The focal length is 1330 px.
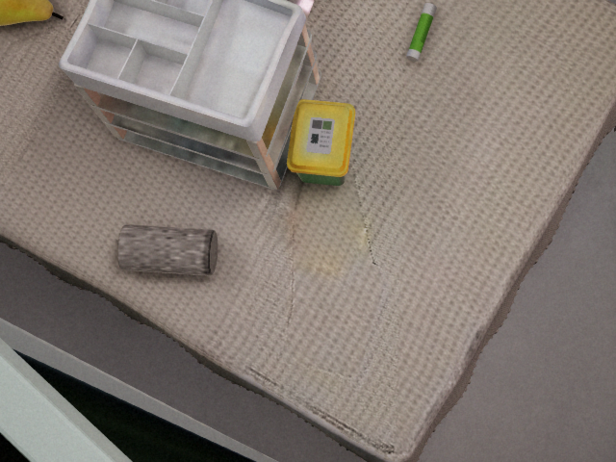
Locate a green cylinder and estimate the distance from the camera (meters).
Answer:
[426,10], 1.596 meters

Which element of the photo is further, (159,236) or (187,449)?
(159,236)

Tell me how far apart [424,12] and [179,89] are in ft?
1.197

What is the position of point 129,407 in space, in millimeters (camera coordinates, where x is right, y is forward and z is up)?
(-86, 639, -85)

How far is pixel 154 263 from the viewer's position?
60.09 inches

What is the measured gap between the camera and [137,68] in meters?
1.416

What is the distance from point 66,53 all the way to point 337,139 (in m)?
0.323

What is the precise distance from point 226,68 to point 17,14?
351 mm

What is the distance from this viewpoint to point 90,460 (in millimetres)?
365

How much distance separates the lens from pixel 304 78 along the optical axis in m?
1.537

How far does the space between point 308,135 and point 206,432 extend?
689mm

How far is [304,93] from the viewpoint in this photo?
1.598m

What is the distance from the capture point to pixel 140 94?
136.8 centimetres

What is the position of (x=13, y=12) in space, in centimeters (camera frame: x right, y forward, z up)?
(-35.9, 161.9, 26.6)

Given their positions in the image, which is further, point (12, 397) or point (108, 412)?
point (108, 412)

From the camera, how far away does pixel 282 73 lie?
1402 millimetres

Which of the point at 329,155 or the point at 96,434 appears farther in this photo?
the point at 329,155

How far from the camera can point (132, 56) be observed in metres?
1.390
